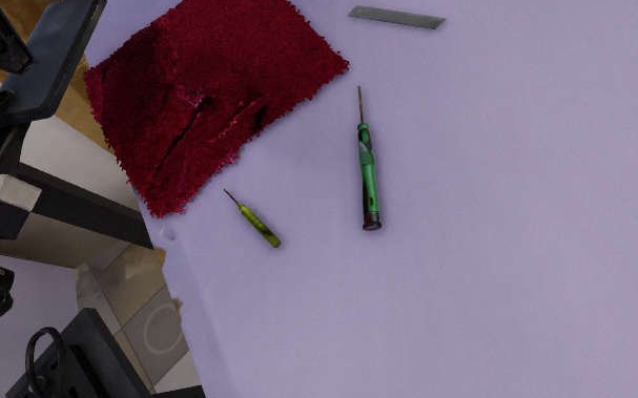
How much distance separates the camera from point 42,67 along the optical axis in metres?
0.354

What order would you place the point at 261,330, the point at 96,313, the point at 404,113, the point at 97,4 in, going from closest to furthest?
1. the point at 261,330
2. the point at 404,113
3. the point at 96,313
4. the point at 97,4

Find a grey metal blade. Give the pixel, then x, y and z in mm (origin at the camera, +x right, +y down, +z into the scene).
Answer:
(396, 17), at (80, -187, 357)

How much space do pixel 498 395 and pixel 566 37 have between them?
11.52 inches

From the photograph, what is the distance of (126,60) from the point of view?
46.6cm

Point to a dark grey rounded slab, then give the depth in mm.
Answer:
(68, 24), 376 mm

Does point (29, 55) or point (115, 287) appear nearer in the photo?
point (29, 55)

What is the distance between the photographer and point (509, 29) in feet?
1.033

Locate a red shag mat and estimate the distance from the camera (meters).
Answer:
[161, 78], 0.431 meters

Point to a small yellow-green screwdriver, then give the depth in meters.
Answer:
[263,227], 0.312 meters

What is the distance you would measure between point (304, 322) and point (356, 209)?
0.100 metres

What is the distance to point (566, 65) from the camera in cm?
28.6

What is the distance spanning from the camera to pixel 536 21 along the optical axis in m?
0.309

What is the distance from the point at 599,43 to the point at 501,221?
0.179 metres

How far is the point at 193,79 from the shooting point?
413 millimetres

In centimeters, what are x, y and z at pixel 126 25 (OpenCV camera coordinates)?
(-26.5, -24.0, 50.1)

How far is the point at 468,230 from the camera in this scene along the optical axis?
266mm

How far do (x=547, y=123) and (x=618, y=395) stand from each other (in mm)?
190

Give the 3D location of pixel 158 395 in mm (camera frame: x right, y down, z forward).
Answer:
(-147, 181, 341)

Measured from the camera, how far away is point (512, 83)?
11.64 inches
